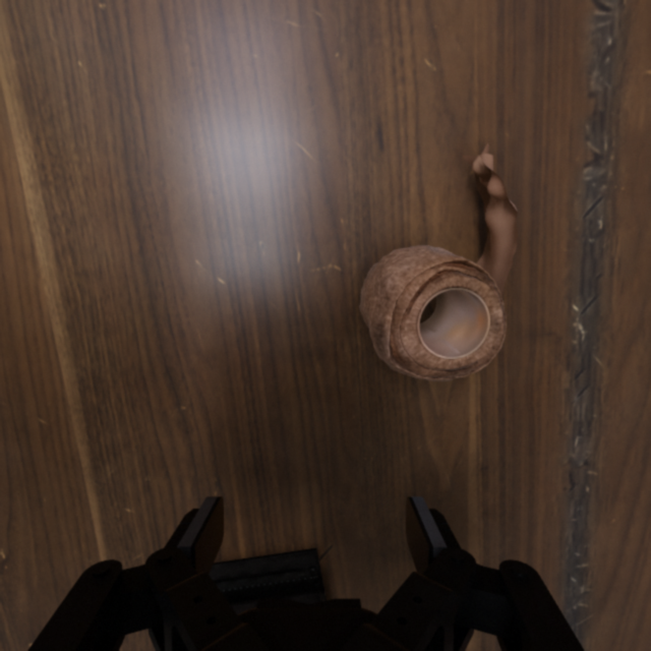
Pick the nearer of the surface at (83, 498) and the brown wrap roll located at (474, 296). Reply in plain English.
That would be the brown wrap roll located at (474, 296).
What's the camera depth reading for the surface at (543, 605)? (in centimeters) Reply in plain English.
About 10.8 centimeters from the camera.
What is the depth value of the surface at (8, 637)? (in centimeters) Reply in plain English.
Approximately 29.7 centimeters.
Tell me the distance between the surface at (135, 42) and the brown wrap roll located at (474, 296). (in centimeters) Reply in plain English.
It comes to 23.9 centimeters.
Determine whether the surface at (261, 397) is positioned at a distance of less than 10 centimeters from the camera.
no
From the surface at (261, 397), how far is the surface at (8, 637)? (in centimeters) Reply in plain English.
Roughly 29.1 centimeters in a straight line.
how far apart the surface at (421, 89) and the surface at (543, 605)
(in centimeters) Reply in plain English.
~25.1 centimeters
